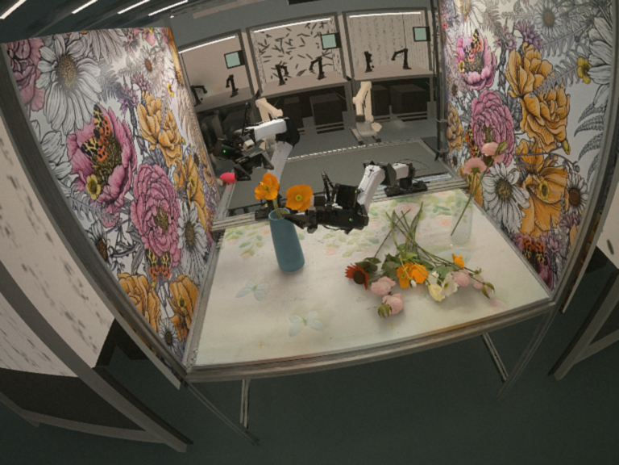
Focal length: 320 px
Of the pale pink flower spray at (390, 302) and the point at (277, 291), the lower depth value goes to the pale pink flower spray at (390, 302).
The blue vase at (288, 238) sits 40.1 inches from the camera.
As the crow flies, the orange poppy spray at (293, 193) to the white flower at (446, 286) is 19.1 inches.
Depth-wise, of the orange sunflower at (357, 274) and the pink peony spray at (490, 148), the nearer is the pink peony spray.
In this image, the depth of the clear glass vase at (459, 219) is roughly 38.8 inches.
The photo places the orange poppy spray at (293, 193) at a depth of 29.7 inches.
